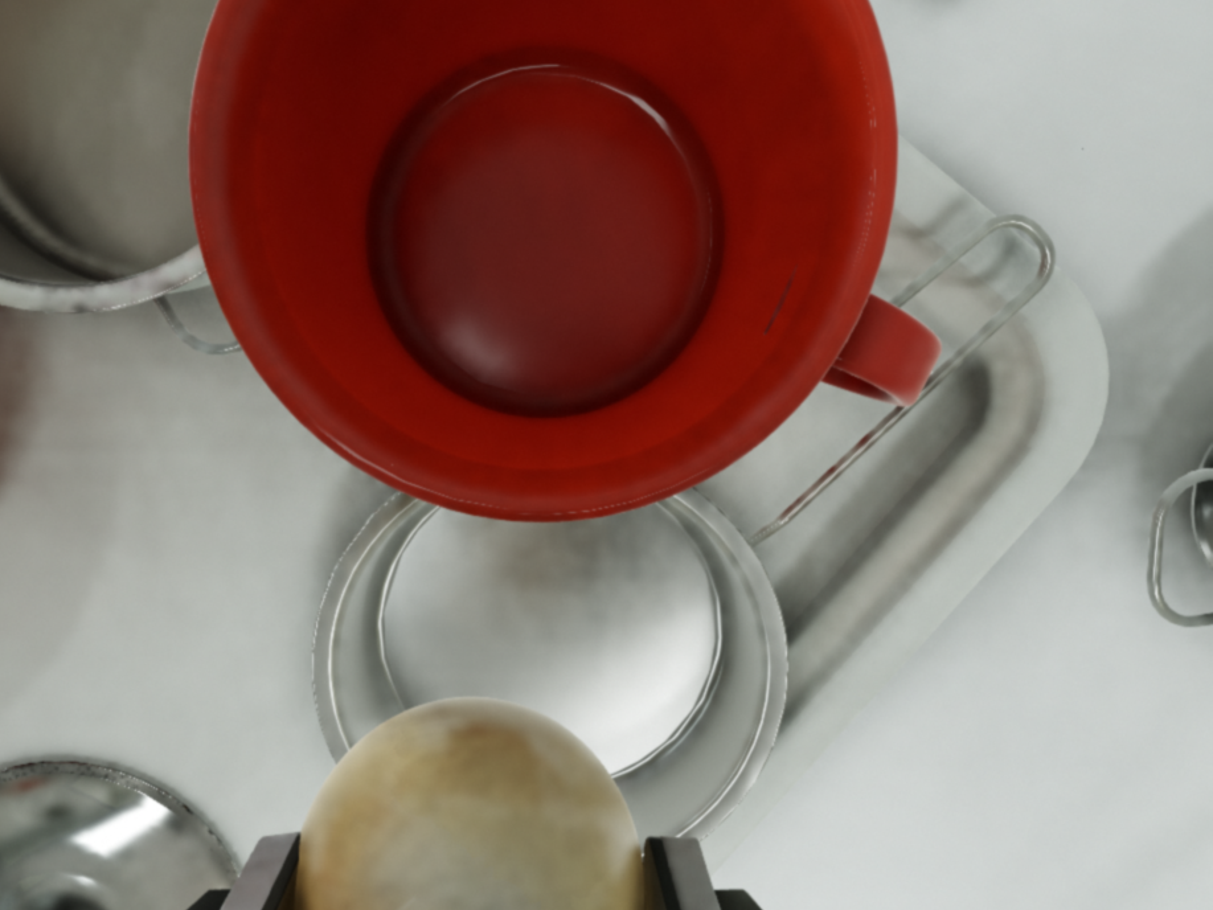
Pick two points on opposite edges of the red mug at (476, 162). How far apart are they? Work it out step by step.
Physical span ≈ 9.0 cm
Opposite edges: (193, 215), (893, 86)
Span in pixels = sqrt((893 - 193)^2 + (215 - 86)^2) = 712 px
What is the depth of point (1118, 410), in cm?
19.3
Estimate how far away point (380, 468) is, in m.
0.11
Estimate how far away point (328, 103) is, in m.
0.13
